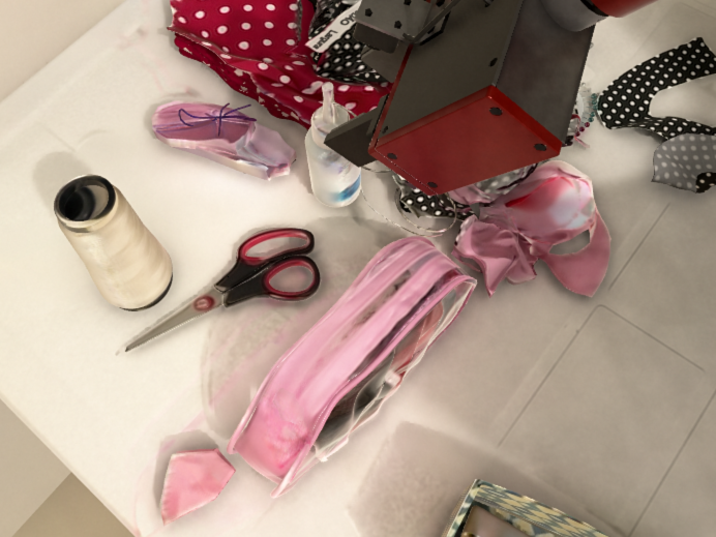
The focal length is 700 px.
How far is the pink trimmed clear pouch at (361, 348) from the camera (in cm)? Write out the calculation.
Physical size ≈ 17.2 cm
Edges: (252, 467), (447, 257)
Apparent size = √((447 - 252)² + (467 - 257)²) = 287 px
Distance = focal length × physical size / apparent size = 700 × 17.2 / 287 = 42.0 cm
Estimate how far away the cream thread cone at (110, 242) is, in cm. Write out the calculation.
Physical size ≈ 4.4 cm
Edges: (83, 261), (142, 222)
Apparent size = √((142 - 83)² + (261 - 222)²) = 71 px
Distance = focal length × physical size / apparent size = 700 × 4.4 / 71 = 43.4 cm
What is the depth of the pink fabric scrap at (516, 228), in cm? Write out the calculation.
Physical size ≈ 11.0 cm
Edges: (459, 229), (607, 228)
Apparent size = √((607 - 459)² + (229 - 228)²) = 148 px
Distance = focal length × physical size / apparent size = 700 × 11.0 / 148 = 52.0 cm
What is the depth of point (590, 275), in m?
0.489
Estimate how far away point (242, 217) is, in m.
0.539
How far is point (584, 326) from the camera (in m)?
0.481
